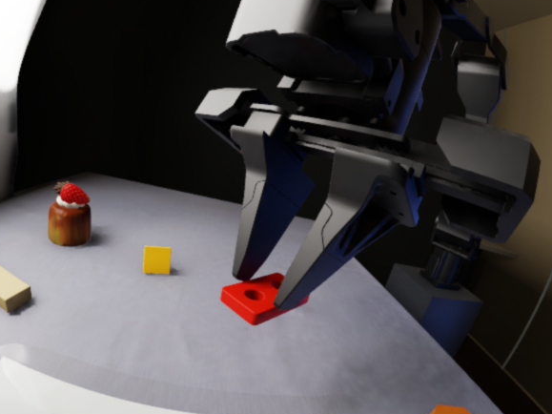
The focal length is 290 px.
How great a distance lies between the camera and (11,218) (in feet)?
0.849

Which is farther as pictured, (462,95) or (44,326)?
(462,95)

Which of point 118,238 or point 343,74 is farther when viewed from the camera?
point 118,238

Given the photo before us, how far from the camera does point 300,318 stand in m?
0.262

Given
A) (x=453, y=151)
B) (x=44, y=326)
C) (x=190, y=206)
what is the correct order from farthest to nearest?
(x=190, y=206)
(x=44, y=326)
(x=453, y=151)

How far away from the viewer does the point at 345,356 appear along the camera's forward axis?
21.5 cm

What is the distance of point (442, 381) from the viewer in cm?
19.4

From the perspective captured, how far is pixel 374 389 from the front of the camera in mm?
178

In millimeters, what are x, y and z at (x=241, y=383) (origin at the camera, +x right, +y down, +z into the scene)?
(-22, 114, 162)

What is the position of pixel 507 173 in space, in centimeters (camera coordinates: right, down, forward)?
(7.2, -1.1, 7.0)

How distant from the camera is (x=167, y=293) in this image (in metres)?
0.242

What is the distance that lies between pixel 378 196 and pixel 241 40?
8.5 cm

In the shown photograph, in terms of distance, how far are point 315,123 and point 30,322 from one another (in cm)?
22.5

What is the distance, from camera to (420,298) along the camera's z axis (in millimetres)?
422

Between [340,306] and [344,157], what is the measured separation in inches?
9.44

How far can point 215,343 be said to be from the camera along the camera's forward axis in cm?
19.5

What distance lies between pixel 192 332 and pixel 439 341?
44.6 cm

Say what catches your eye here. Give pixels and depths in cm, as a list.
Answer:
- beige block (9,300): 13.5 cm
